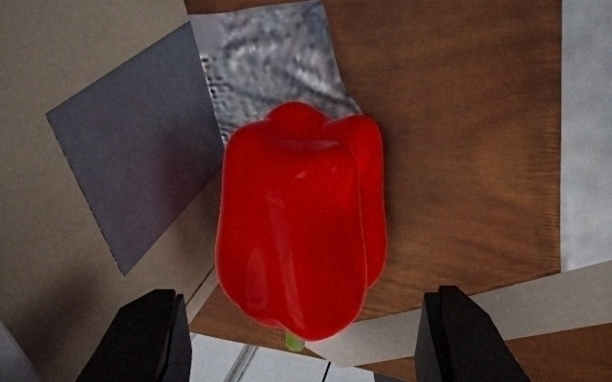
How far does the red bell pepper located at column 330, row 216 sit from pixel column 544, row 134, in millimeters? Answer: 59 millimetres.
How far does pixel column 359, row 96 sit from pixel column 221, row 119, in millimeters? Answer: 49 millimetres.
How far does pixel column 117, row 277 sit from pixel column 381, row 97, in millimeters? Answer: 86 millimetres.
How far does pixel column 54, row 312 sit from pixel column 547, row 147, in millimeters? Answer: 127 millimetres.
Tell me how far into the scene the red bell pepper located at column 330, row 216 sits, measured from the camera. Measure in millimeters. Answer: 128 millimetres.
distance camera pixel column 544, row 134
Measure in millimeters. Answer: 134 millimetres.
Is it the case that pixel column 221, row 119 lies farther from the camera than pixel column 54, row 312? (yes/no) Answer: Yes.
